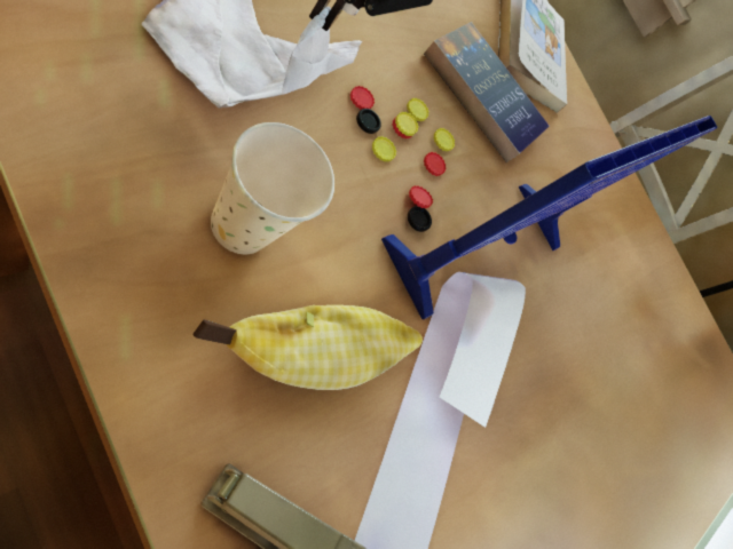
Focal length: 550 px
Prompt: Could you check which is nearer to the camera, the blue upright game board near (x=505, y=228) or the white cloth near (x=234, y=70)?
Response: blue upright game board

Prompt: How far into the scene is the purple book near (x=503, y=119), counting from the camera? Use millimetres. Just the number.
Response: 752

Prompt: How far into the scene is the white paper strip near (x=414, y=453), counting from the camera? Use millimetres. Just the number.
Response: 537

